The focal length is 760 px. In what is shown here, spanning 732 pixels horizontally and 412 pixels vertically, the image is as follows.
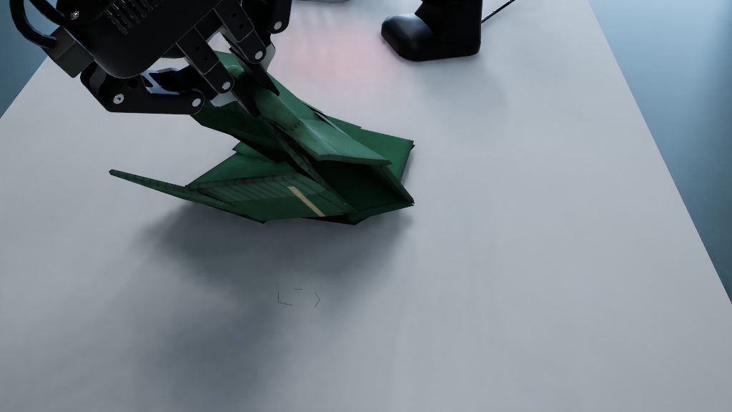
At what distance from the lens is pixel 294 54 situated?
80.5 centimetres

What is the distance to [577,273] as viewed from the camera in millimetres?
579

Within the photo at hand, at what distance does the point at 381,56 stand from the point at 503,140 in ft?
0.608

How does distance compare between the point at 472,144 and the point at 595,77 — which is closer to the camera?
the point at 472,144

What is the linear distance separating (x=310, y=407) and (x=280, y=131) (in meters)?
0.168

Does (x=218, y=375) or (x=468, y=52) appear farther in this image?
(x=468, y=52)

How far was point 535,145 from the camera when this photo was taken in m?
0.712

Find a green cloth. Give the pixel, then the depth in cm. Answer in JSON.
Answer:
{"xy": [326, 154], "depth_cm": 44.1}

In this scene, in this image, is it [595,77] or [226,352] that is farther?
[595,77]

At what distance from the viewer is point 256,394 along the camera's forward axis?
0.465 meters

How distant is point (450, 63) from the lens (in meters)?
0.824

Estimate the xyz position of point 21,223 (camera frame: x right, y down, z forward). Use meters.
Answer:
(-0.255, 0.013, 0.563)

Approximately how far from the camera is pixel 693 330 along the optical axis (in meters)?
0.543

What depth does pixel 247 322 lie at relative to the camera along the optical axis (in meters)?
0.510

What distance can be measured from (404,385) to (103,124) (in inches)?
14.59

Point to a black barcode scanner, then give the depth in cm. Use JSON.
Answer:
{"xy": [462, 37], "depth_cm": 82.2}

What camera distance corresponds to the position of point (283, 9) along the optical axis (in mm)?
406

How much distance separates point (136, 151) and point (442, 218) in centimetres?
26.4

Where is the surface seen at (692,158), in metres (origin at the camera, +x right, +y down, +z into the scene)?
(0.910, -0.133, 2.121)
